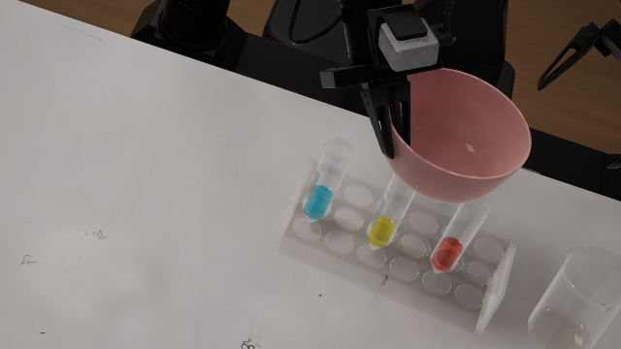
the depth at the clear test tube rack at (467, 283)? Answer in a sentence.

The distance between the lens and the clear test tube rack at (467, 283) is 1.22 metres.

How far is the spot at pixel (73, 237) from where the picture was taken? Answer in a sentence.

From the look of it, the spot at pixel (73, 237) is 1.22 metres from the camera.

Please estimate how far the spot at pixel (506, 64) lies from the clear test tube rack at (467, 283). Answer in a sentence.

The direct distance between the spot at pixel (506, 64) and the clear test tube rack at (467, 283) works out to 1.22 metres.

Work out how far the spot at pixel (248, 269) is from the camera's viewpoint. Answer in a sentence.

The camera depth at the spot at pixel (248, 269) is 1.25 metres.

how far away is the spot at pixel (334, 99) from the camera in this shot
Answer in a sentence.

In camera coordinates, the spot at pixel (334, 99) has a depth of 1.62 metres.

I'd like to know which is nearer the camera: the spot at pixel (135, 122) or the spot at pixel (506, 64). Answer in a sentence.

Looking at the spot at pixel (135, 122) and the spot at pixel (506, 64), what sits nearer the lens is the spot at pixel (135, 122).

